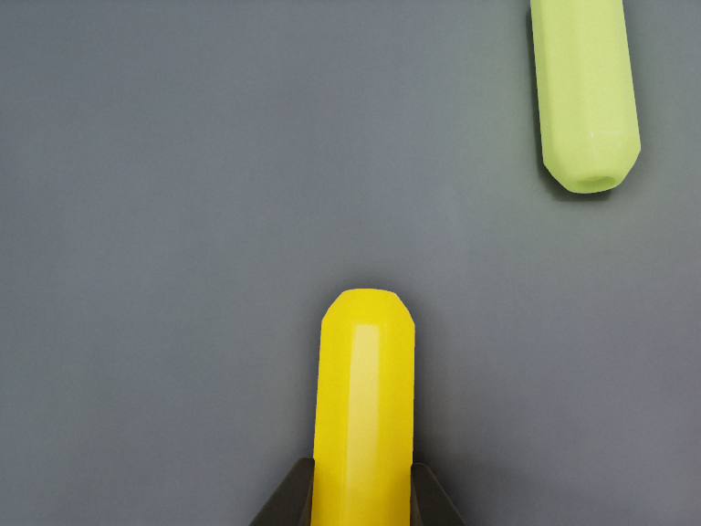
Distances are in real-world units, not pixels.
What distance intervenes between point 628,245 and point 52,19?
146 mm

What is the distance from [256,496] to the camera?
113mm

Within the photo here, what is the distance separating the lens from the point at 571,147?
115 millimetres

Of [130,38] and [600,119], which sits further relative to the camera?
[130,38]

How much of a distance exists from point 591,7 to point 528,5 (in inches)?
0.99

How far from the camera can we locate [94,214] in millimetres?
129

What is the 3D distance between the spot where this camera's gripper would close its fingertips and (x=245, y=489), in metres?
0.024

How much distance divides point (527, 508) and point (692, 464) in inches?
1.35

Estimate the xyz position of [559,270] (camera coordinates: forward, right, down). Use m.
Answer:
(0.124, 0.045, 0.002)

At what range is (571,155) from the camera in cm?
11.5

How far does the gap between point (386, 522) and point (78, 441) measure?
65 millimetres

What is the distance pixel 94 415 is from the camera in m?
0.118

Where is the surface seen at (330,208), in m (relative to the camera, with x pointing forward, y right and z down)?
(0.129, -0.004, -0.012)

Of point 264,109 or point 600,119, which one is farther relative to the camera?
point 264,109

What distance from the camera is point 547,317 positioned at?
0.122 metres

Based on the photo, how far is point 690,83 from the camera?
13.6 centimetres

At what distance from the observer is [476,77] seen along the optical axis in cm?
13.7

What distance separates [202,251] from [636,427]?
0.097m

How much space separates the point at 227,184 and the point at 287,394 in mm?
49

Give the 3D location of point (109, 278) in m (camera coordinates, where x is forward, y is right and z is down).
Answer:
(0.125, -0.052, 0.003)

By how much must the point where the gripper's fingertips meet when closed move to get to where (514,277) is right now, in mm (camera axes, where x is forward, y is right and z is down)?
(17, 33, -38)

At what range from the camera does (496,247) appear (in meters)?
0.126

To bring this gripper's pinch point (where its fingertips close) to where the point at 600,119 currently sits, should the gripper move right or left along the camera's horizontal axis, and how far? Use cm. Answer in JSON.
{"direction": "right", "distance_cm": 4.7}
